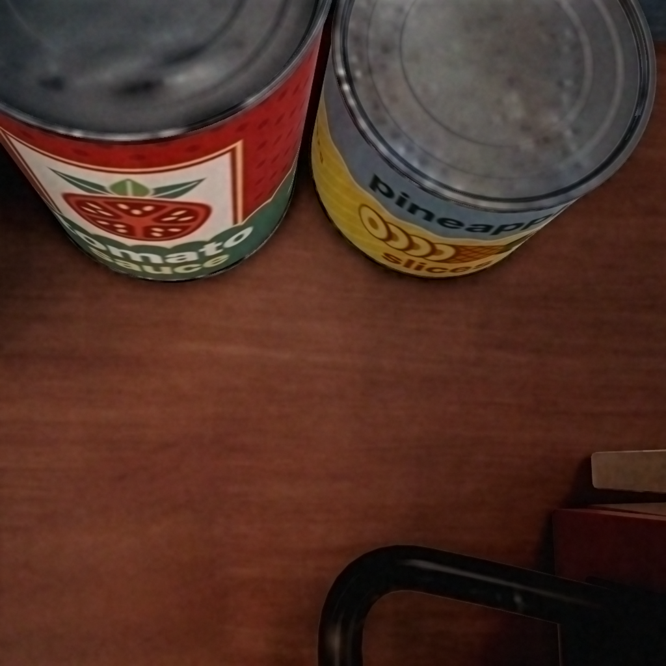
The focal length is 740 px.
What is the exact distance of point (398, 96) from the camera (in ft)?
0.46

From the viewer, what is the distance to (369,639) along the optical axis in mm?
171

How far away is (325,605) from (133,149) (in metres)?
0.08

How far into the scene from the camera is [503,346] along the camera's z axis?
0.613 feet

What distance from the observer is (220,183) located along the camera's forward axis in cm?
12.6

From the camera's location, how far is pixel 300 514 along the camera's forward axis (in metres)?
0.17

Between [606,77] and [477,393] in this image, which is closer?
[606,77]

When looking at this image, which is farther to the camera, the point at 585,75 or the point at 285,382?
the point at 285,382

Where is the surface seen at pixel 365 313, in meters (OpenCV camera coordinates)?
(0.008, -0.005, 0.184)

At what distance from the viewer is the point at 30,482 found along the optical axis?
0.17 metres

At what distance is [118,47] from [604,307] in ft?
0.45

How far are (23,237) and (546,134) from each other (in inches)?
4.80

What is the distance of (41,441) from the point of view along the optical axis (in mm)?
170

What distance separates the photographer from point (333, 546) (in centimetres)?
17.3

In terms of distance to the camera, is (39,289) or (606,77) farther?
(39,289)

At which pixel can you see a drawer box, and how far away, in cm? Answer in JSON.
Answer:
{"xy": [623, 471], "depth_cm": 16.4}

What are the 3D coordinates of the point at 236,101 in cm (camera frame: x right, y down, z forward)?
(-1.4, -3.4, 10.8)

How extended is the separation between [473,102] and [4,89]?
0.270 feet
